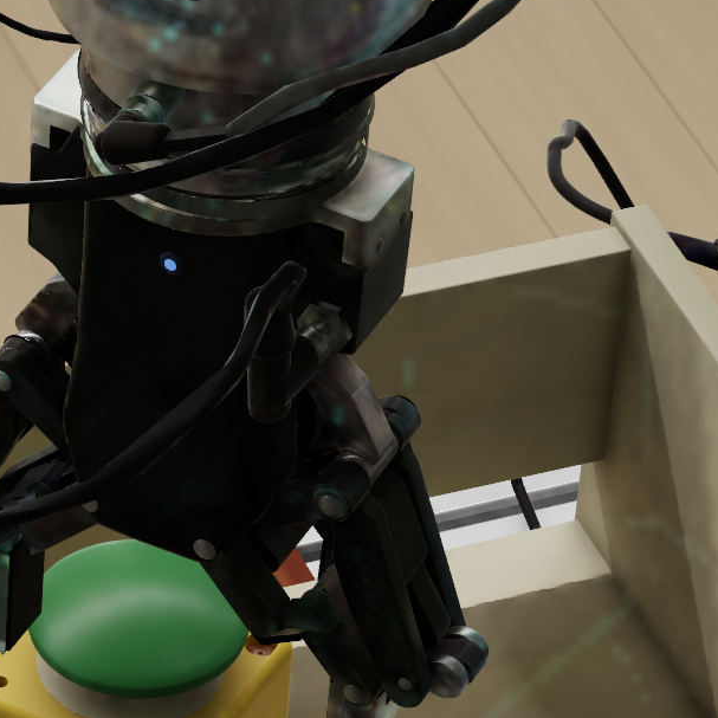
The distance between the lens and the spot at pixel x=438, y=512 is 7.3ft.
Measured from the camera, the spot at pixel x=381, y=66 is 4.4ft away.
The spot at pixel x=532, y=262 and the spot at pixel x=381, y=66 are 1.2ft apart.
